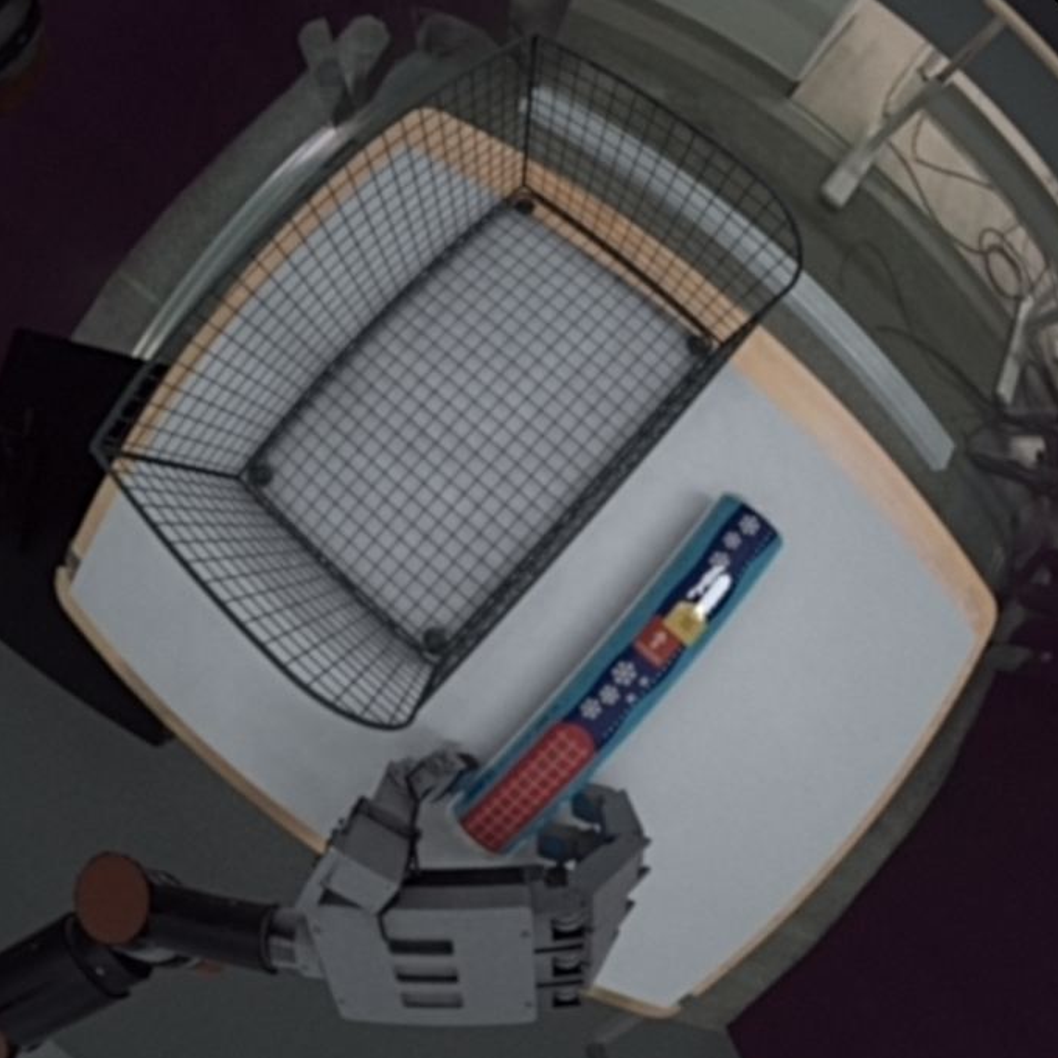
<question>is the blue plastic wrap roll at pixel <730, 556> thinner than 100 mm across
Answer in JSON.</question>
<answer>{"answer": true}</answer>
